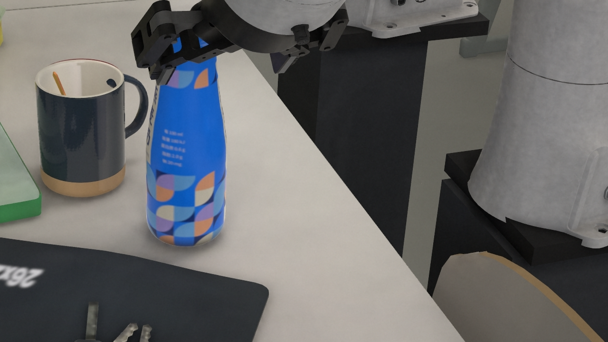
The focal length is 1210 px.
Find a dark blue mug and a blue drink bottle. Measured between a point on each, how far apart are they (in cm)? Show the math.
Dark blue mug: pixel (93, 109), depth: about 105.0 cm
Blue drink bottle: pixel (191, 194), depth: about 100.2 cm
Offset in the image plane: about 11.5 cm
Depth offset = 105.0 - 100.2 = 4.8 cm
Distance = sqrt(offset in the image plane^2 + depth offset^2) = sqrt(11.5^2 + 4.8^2) = 12.5 cm
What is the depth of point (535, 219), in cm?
106.6
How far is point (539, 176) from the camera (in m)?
1.053
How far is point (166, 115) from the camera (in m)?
0.975
